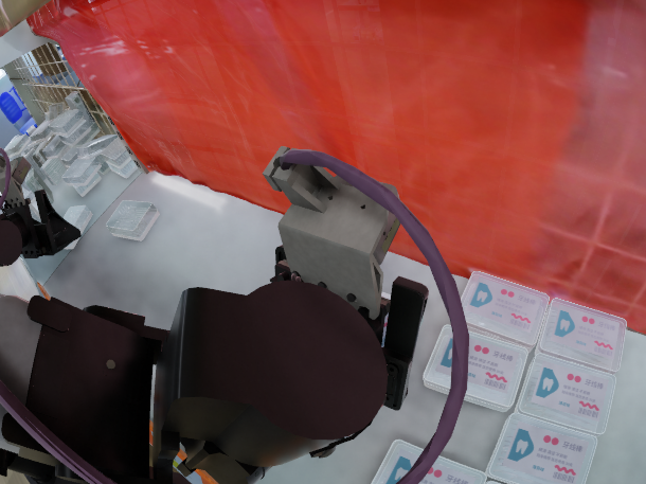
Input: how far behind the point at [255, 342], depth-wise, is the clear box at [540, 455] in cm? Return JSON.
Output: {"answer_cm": 11.4}
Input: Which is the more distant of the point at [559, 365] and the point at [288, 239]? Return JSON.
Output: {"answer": "point at [559, 365]"}
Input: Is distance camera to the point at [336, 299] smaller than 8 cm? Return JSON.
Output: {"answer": false}
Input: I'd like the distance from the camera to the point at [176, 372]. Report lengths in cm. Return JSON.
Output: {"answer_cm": 9.8}
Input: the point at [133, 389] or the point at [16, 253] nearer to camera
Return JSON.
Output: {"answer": "point at [133, 389]"}
